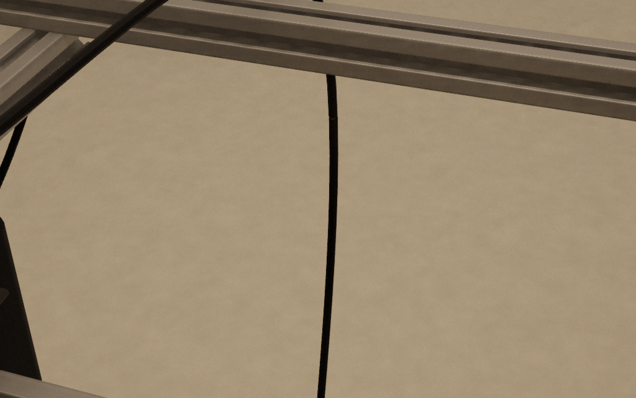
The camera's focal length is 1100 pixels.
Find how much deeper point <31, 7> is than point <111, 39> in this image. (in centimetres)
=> approx. 12.0 cm
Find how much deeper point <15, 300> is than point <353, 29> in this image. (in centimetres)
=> approx. 12.4 cm
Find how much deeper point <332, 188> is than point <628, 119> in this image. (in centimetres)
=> approx. 14.1 cm
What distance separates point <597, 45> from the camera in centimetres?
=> approx. 38.4 cm
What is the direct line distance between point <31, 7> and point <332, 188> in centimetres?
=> approx. 16.0 cm
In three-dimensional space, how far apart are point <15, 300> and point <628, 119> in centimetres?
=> approx. 29.8 cm
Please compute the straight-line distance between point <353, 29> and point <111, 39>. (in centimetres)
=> approx. 10.2 cm
